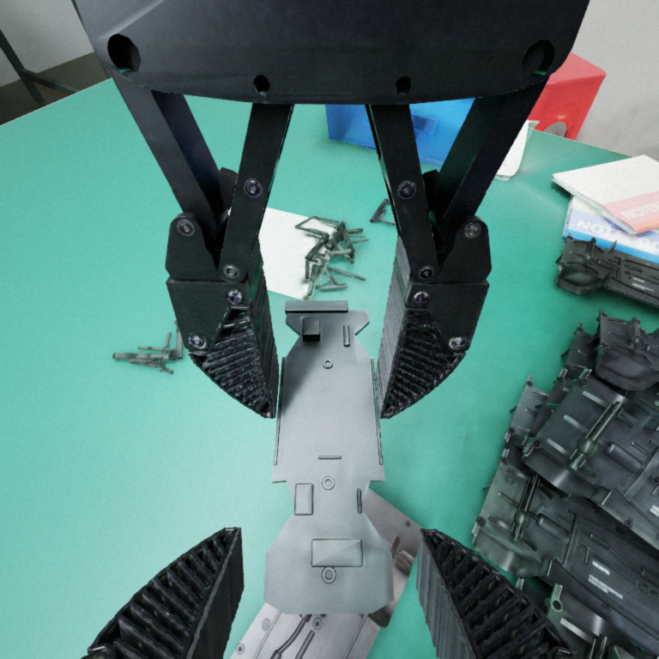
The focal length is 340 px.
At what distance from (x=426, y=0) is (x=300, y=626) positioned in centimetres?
28.9

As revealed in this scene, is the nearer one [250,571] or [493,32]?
[493,32]

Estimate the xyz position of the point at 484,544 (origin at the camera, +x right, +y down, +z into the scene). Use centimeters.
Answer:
(11.6, 16.1, 25.6)

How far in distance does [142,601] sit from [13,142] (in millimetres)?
771

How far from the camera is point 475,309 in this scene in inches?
4.30

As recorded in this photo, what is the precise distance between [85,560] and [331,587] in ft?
0.782

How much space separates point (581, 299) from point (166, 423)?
46.1 cm

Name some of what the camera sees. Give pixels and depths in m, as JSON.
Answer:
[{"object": "black toy car chassis", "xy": [584, 279], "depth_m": 0.389}, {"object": "notebook", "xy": [630, 179], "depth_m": 0.490}, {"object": "flat grey chassis", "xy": [341, 572], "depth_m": 0.122}]

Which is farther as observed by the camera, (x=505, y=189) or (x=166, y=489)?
(x=505, y=189)

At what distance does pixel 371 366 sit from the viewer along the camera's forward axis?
16.7 cm

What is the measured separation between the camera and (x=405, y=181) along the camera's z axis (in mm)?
83

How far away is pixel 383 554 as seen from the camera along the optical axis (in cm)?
12.5

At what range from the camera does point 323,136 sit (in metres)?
0.585

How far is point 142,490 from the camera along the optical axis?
10.96 inches

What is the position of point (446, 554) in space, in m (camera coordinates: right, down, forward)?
(0.040, 0.078, 0.117)

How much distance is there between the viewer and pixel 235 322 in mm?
112

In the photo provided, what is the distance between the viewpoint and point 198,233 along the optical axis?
92 mm

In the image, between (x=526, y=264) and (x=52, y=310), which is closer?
(x=52, y=310)
